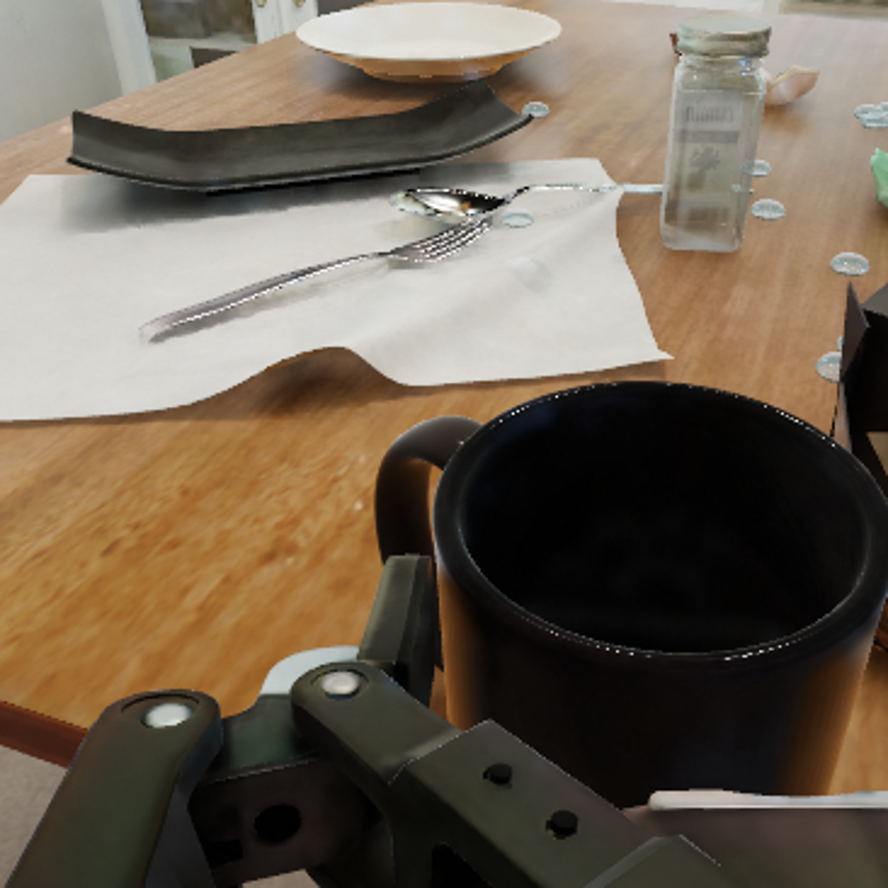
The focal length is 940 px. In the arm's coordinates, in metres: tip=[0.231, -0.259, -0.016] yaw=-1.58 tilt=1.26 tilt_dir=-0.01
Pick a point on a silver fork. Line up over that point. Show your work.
Silver fork: at (156, 328)
Where the gripper would land: (642, 811)
Error right in the picture ≈ -0.183 m
Error up in the picture ≈ 0.242 m
Picture right, in the arm's axes = (cos(yaw), sin(yaw)) = (cos(-1.58), sin(-1.58)) = (-0.009, -1.000)
Picture up, in the arm's axes = (-sin(yaw), cos(yaw)) = (1.000, -0.009)
Move = error right · picture right + error up · picture up = -0.183 · (-0.009, -1.000) + 0.242 · (1.000, -0.009) = (0.244, 0.181) m
Target = tip + move = (0.231, -0.259) + (0.244, 0.181) = (0.475, -0.078) m
Distance to move = √(0.244² + 0.181²) = 0.304 m
Lined up before the move (within 0.02 m)? 0.304 ≥ 0.02, so no
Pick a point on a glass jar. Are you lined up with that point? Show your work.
Glass jar: at (709, 93)
Where the gripper would land: (642, 811)
Error right in the picture ≈ 0.065 m
Error up in the picture ≈ 0.338 m
Picture right, in the arm's axes = (cos(yaw), sin(yaw)) = (cos(-1.58), sin(-1.58)) = (-0.009, -1.000)
Picture up, in the arm's axes = (-sin(yaw), cos(yaw)) = (1.000, -0.009)
Move = error right · picture right + error up · picture up = 0.065 · (-0.009, -1.000) + 0.338 · (1.000, -0.009) = (0.337, -0.068) m
Target = tip + move = (0.231, -0.259) + (0.337, -0.068) = (0.568, -0.327) m
Distance to move = √(0.337² + (-0.068)²) = 0.344 m
Lined up (within 0.02 m)? 0.344 ≥ 0.02, so no
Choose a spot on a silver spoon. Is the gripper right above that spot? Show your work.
Silver spoon: at (423, 205)
Where the gripper would land: (642, 811)
Error right in the picture ≈ -0.078 m
Error up in the picture ≈ 0.380 m
Picture right, in the arm's axes = (cos(yaw), sin(yaw)) = (cos(-1.58), sin(-1.58)) = (-0.009, -1.000)
Picture up, in the arm's axes = (-sin(yaw), cos(yaw)) = (1.000, -0.009)
Move = error right · picture right + error up · picture up = -0.078 · (-0.009, -1.000) + 0.380 · (1.000, -0.009) = (0.381, 0.075) m
Target = tip + move = (0.231, -0.259) + (0.381, 0.075) = (0.612, -0.184) m
Distance to move = √(0.381² + 0.075²) = 0.388 m
Lined up (within 0.02 m)? 0.388 ≥ 0.02, so no
